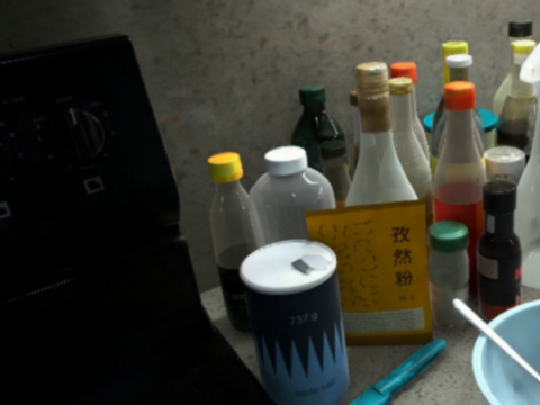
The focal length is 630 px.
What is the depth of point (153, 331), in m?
0.608
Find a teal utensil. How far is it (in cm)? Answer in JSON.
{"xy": [403, 378], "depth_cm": 60.0}
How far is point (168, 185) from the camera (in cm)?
57.4
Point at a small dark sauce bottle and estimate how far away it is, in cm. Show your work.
Position in the image: (496, 302)
Endpoints: (477, 266), (521, 266)
Apparent size = 521 - 477 = 44 px
Real size ≈ 4.5 cm
Distance from the camera = focal length * real size / apparent size = 630 * 4.5 / 44 = 64.4 cm
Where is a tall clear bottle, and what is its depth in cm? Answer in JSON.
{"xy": [372, 170], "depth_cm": 60.5}
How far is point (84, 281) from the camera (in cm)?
57.2
